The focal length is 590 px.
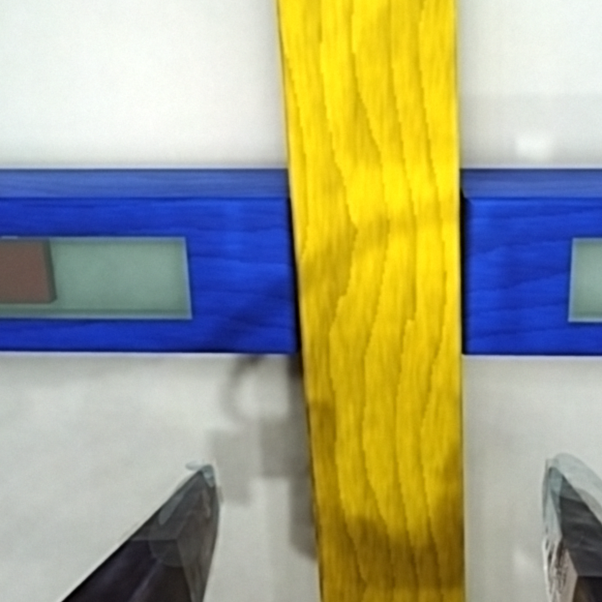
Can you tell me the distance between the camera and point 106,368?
0.496 ft

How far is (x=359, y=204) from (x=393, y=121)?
1.4 cm

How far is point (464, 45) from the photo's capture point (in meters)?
0.11

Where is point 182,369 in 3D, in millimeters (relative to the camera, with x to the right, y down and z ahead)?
(-26, 14, 148)

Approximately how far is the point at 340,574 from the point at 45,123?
10.7 cm

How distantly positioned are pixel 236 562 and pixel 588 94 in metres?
0.14

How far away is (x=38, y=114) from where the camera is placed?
13.2 cm

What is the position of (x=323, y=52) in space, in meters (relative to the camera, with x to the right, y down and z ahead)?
(0.003, -0.036, 0.081)

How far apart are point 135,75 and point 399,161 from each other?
0.07 m

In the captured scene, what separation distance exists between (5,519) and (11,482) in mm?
11

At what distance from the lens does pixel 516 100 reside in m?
0.11

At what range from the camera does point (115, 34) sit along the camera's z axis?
0.12 metres

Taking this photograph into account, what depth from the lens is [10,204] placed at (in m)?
0.10

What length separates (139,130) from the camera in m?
0.13

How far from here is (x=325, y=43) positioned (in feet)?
0.27

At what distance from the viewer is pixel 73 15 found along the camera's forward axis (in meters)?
0.12

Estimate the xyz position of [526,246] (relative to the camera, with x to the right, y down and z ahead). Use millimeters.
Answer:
(35, -9, 86)
